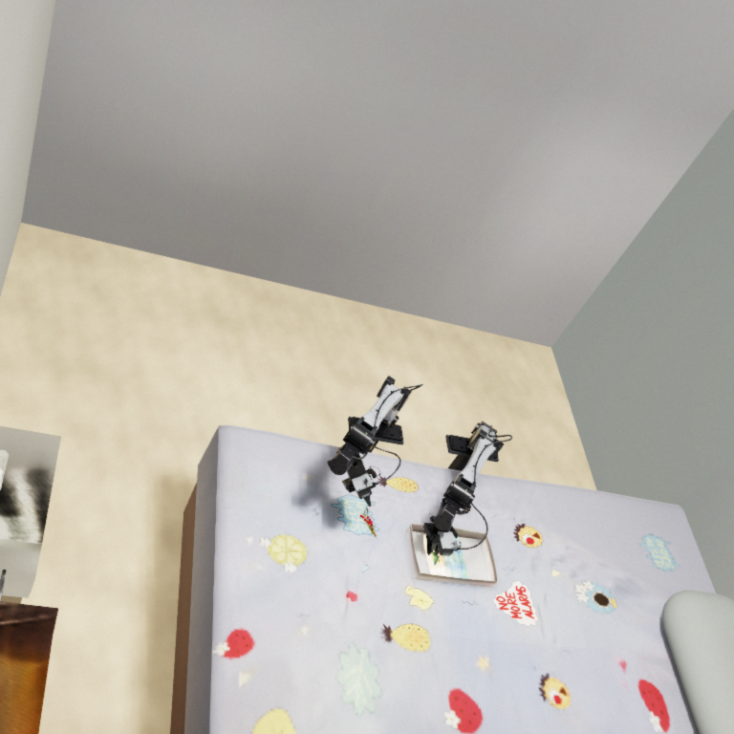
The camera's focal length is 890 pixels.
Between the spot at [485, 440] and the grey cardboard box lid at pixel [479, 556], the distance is 41 centimetres.
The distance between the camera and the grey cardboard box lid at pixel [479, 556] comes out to 303 centimetres.
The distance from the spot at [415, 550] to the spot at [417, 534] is 7 centimetres.
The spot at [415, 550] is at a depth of 294 centimetres.
